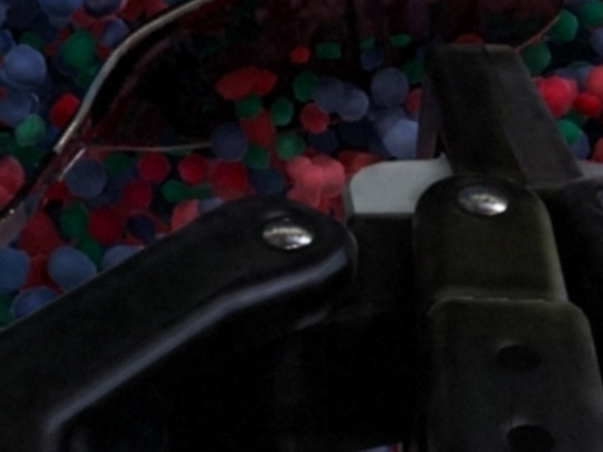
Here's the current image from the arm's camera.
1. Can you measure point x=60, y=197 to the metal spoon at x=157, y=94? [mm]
22mm
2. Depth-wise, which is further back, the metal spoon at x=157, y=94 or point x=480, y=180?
The metal spoon at x=157, y=94
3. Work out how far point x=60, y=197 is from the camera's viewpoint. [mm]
193mm
